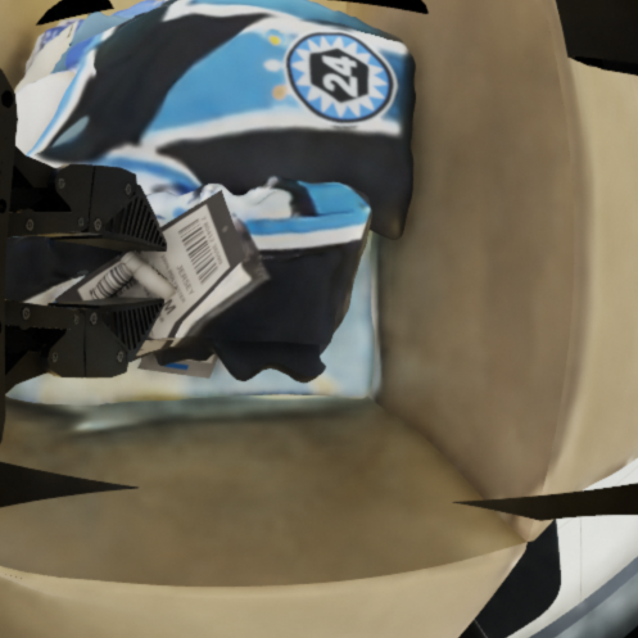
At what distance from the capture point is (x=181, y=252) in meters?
0.201

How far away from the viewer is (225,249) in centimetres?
20.5

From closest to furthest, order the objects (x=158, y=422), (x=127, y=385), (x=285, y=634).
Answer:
(x=285, y=634), (x=158, y=422), (x=127, y=385)

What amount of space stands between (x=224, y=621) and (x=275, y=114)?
23.4 cm

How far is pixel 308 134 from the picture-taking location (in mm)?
214

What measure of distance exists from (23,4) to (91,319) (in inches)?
14.20

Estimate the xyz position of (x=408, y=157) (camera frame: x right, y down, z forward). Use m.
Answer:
(0.056, -0.100, 0.238)

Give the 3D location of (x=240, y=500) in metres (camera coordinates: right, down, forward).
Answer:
(-0.031, 0.072, 0.151)

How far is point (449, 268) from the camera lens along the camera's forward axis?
7.78 inches

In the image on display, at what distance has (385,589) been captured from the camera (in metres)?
0.110

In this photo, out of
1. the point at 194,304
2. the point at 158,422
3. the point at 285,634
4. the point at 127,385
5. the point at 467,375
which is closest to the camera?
the point at 285,634

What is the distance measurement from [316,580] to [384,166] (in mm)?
215

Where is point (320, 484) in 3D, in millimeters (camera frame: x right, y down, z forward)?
(1, 71, 168)

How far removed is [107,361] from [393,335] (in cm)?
18.1

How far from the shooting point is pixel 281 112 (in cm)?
20.7

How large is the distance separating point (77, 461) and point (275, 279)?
13.0cm

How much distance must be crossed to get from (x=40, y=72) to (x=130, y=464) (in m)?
0.306

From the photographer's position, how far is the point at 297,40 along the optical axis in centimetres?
20.1

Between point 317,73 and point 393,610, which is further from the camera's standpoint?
point 317,73

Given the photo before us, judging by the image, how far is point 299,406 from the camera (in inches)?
11.04

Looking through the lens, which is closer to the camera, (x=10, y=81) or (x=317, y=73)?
(x=317, y=73)

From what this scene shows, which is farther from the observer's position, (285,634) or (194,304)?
(194,304)

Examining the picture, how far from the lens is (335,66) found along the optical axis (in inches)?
8.37
